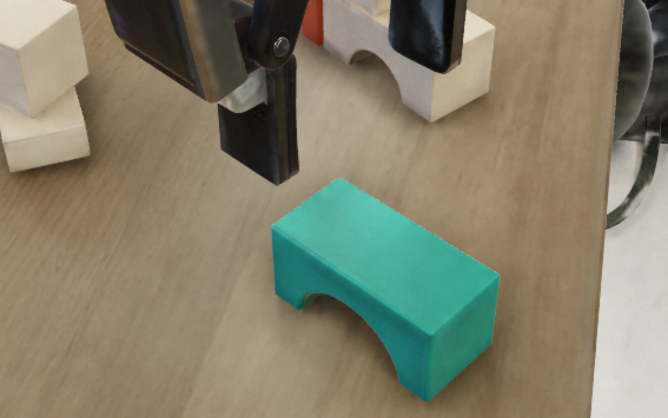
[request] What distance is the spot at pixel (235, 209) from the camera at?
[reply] About 370 millimetres.
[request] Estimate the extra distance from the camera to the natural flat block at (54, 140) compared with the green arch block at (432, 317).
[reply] About 83 millimetres.
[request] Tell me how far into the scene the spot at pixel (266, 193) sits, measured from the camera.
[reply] About 375 millimetres.
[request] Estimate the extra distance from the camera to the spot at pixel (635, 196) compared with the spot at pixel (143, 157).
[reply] About 967 millimetres.
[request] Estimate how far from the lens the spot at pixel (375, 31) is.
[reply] About 401 millimetres.
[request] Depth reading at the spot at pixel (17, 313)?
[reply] About 337 millimetres.
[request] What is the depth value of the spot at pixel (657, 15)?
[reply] About 1578 millimetres.
